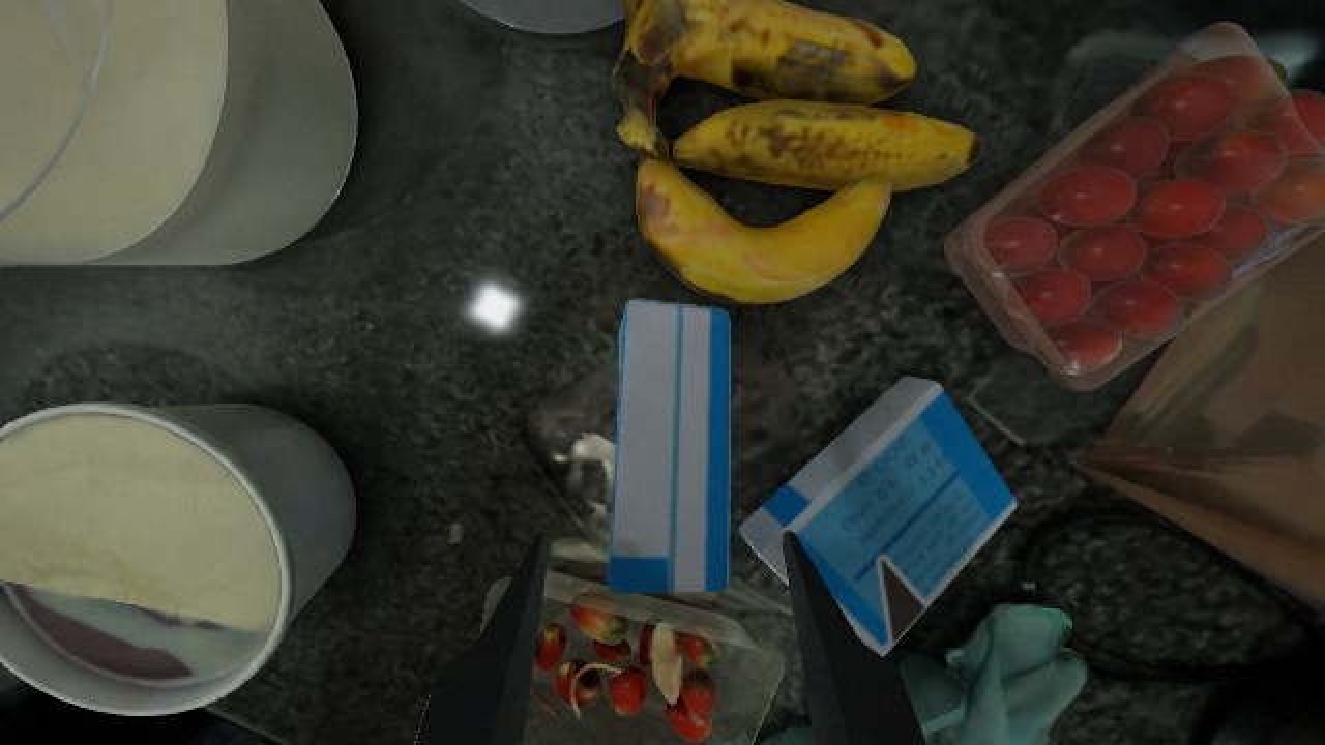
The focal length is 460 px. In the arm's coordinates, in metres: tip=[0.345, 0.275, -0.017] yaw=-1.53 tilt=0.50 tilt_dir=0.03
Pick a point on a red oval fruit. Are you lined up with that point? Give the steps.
Red oval fruit: pixel (698, 683)
Spot straight below the gripper: (667, 517)
Error right in the picture ≈ 0.017 m
Error up in the picture ≈ -0.141 m
Picture right, in the arm's axes = (cos(yaw), sin(yaw)) = (cos(-1.53), sin(-1.53)) = (0.041, -0.999)
Picture up, in the arm's axes = (-sin(yaw), cos(yaw)) = (0.999, 0.041)
Move = error right × picture right + error up × picture up = 0.017 × (0.041, -0.999) + (-0.141) × (0.999, 0.041) = (-0.140, -0.023) m
New position = tip + move = (0.345, 0.275) + (-0.140, -0.023) = (0.205, 0.252) m
Distance to move = √((-0.140)² + (-0.023)²) = 0.142 m
Lined up (within 0.02 m)? 0.142 ≥ 0.02, so no
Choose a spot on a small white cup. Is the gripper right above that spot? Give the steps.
Small white cup: pixel (212, 516)
Spot straight below the gripper: (667, 517)
Error right in the picture ≈ -0.183 m
Error up in the picture ≈ -0.026 m
Picture right, in the arm's axes = (cos(yaw), sin(yaw)) = (cos(-1.53), sin(-1.53)) = (0.041, -0.999)
Picture up, in the arm's axes = (-sin(yaw), cos(yaw)) = (0.999, 0.041)
Move = error right × picture right + error up × picture up = -0.183 × (0.041, -0.999) + (-0.026) × (0.999, 0.041) = (-0.033, 0.182) m
New position = tip + move = (0.345, 0.275) + (-0.033, 0.182) = (0.312, 0.457) m
Distance to move = √((-0.033)² + 0.182²) = 0.185 m
Lined up (within 0.02 m)? 0.185 ≥ 0.02, so no
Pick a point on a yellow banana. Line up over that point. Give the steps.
Yellow banana: pixel (874, 147)
Spot straight below the gripper: (667, 517)
Error right in the picture ≈ 0.088 m
Error up in the picture ≈ 0.124 m
Picture right, in the arm's axes = (cos(yaw), sin(yaw)) = (cos(-1.53), sin(-1.53)) = (0.041, -0.999)
Picture up, in the arm's axes = (-sin(yaw), cos(yaw)) = (0.999, 0.041)
Move = error right × picture right + error up × picture up = 0.088 × (0.041, -0.999) + 0.124 × (0.999, 0.041) = (0.127, -0.083) m
New position = tip + move = (0.345, 0.275) + (0.127, -0.083) = (0.472, 0.192) m
Distance to move = √(0.127² + (-0.083)²) = 0.152 m
Lined up already (within 0.02 m)? 0.152 ≥ 0.02, so no
